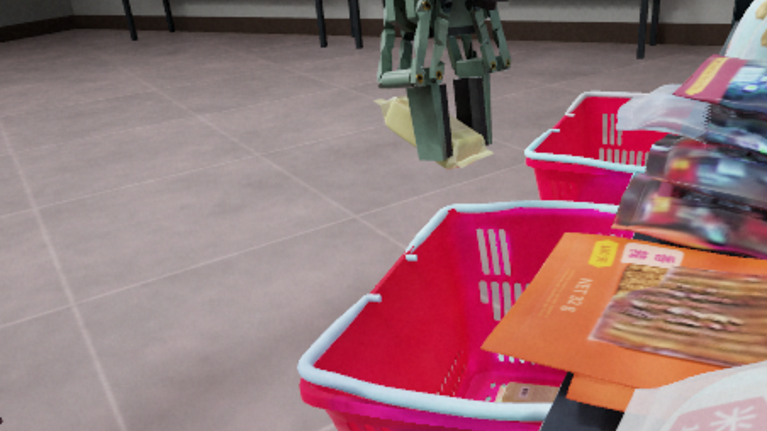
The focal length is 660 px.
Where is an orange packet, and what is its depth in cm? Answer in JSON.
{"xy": [587, 394], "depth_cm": 26.1}
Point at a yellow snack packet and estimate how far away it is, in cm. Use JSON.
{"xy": [464, 136], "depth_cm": 46.5}
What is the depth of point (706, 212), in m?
0.366
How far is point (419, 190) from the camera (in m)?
1.657
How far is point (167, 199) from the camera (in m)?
1.695
